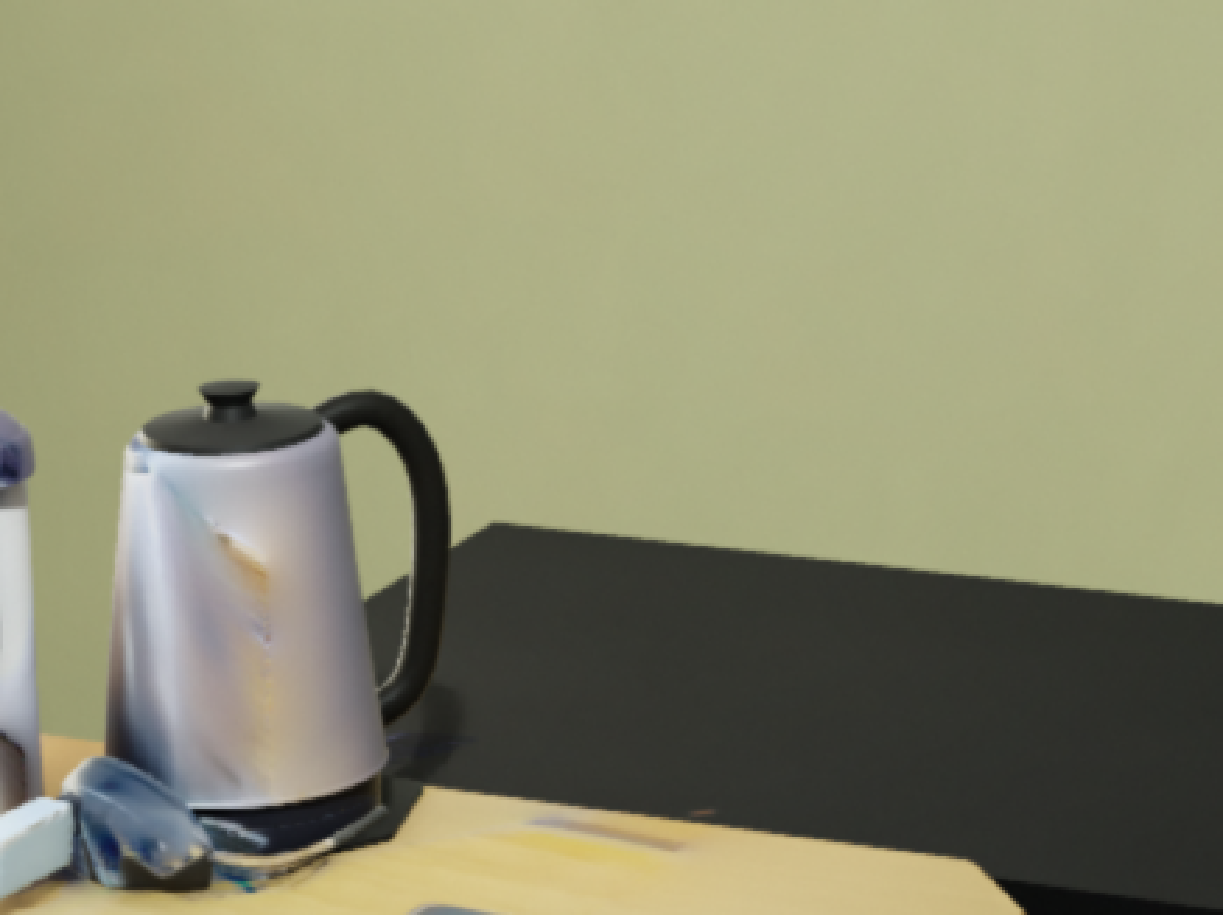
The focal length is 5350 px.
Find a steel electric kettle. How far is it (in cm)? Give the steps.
Pixel: (219, 608)
Opposite edges: (112, 608), (441, 632)
Span in the image = √((441 - 112)² + (632 - 608)²) = 330 px
Physical span ≈ 18.4 cm
Distance from the camera = focal length × physical span / span in the image = 5350 × 18.4 / 330 = 298.3 cm
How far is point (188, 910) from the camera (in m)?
2.747
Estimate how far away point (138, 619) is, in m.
2.778
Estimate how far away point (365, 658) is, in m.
2.809
